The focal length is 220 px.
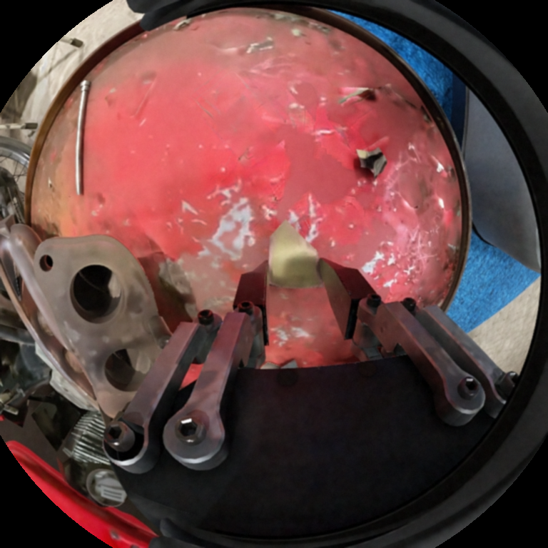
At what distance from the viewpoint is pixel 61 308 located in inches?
3.41

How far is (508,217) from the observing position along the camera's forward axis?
175 mm

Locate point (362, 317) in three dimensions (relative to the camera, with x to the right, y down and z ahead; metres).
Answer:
(0.030, 0.015, 0.070)

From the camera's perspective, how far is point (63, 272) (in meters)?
0.09

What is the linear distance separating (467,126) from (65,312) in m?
0.54

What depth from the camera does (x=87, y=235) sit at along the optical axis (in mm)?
94

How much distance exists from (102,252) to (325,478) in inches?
5.60

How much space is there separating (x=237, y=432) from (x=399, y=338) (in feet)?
0.15

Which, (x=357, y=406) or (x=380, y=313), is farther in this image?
(x=380, y=313)

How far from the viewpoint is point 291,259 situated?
12.8 centimetres

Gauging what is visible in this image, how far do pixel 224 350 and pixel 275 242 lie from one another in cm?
8.9

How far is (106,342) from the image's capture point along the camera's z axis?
11.0cm

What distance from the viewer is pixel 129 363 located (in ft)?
0.49

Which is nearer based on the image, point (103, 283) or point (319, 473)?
point (319, 473)

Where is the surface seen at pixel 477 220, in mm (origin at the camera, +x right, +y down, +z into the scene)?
(359, -94, 259)

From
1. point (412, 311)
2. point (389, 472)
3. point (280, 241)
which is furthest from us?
point (280, 241)

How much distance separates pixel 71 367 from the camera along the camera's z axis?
0.17 m

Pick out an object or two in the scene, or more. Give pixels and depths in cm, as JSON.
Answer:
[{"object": "pale yellow-green scrap", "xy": [297, 265], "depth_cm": 13.0}, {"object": "thin silver metal rod", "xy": [78, 158], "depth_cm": 12.8}]
